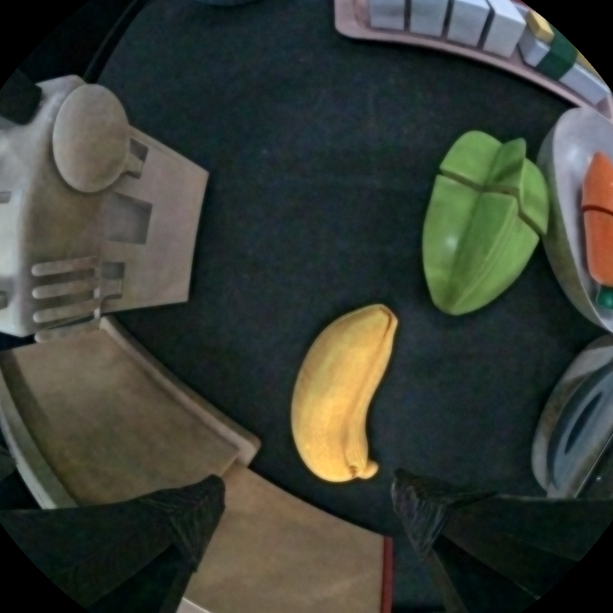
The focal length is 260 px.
**For this image, is the yellow toy banana @ (326, 369) less than 5 centimetres away from the camera? Yes or no?**
No.

**For this image, is pixel (385, 110) less than 20 centimetres away from the camera? Yes or no?**
Yes.

**For this image, is the green toy vegetable @ (462, 243) less than 10 centimetres away from the camera? Yes or no?**
Yes.

